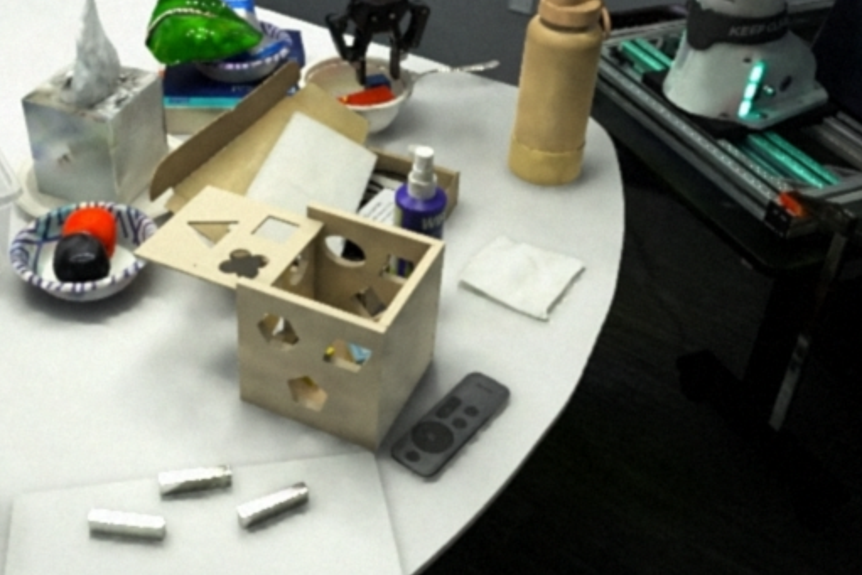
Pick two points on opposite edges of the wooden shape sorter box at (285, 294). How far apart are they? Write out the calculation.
Physical size ≈ 19.7 cm
Edges: (252, 404), (314, 202)
Apparent size = √((314 - 252)² + (404 - 202)²) = 211 px
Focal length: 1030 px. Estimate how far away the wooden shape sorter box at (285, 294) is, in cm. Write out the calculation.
Distance = focal length × physical size / apparent size = 1030 × 19.7 / 211 = 96.2 cm
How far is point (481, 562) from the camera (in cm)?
174.3
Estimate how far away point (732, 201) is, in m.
1.279
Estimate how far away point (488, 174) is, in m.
1.314
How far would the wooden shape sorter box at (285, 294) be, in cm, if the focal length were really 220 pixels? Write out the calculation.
Distance = focal length × physical size / apparent size = 220 × 19.7 / 211 = 20.5 cm
